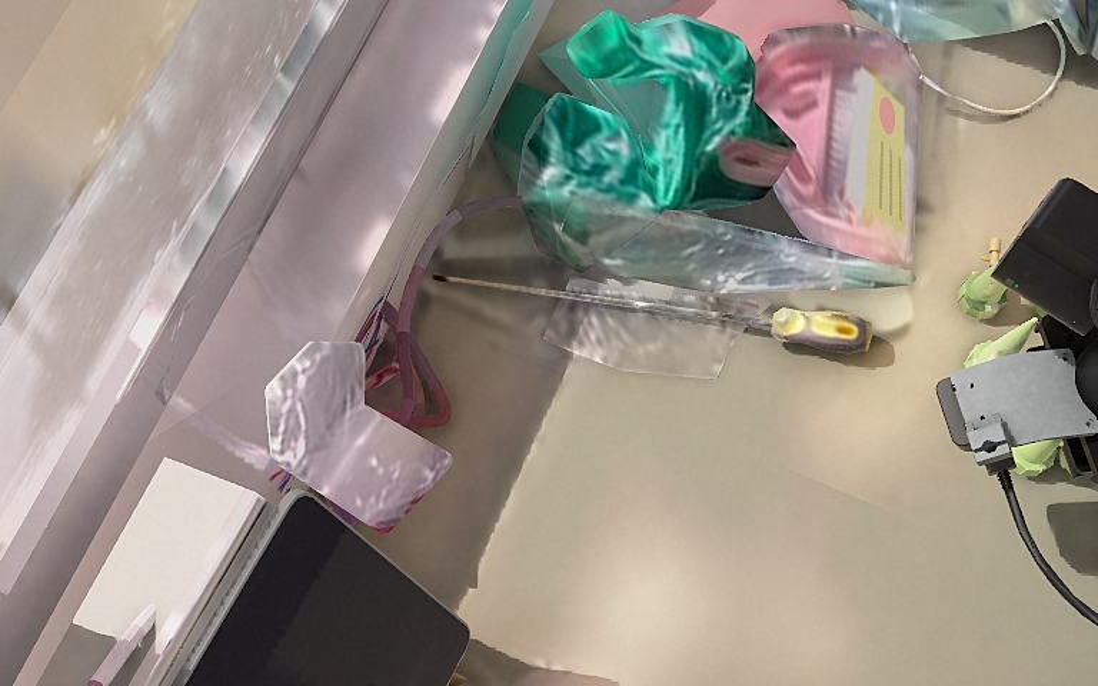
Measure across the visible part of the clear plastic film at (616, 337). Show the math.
Real span ≈ 12.7 cm
Endpoints: (546, 328), (728, 353)
Apparent span = √((728 - 546)² + (353 - 328)²) = 184 px
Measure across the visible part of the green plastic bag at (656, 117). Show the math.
Real span ≈ 17.5 cm
Endpoints: (516, 184), (756, 70)
Apparent span = √((756 - 516)² + (184 - 70)²) = 266 px
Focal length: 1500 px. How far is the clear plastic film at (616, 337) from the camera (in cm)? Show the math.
Depth = focal length × real span / apparent span = 1500 × 12.7 / 184 = 103.5 cm
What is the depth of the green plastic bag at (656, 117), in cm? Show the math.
Depth = focal length × real span / apparent span = 1500 × 17.5 / 266 = 98.7 cm
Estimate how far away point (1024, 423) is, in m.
0.851
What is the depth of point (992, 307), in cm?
103.8
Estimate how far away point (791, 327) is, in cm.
101.7
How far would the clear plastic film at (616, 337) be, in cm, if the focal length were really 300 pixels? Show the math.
Depth = focal length × real span / apparent span = 300 × 12.7 / 184 = 20.7 cm
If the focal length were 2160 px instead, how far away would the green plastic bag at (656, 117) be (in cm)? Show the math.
Depth = focal length × real span / apparent span = 2160 × 17.5 / 266 = 142.1 cm
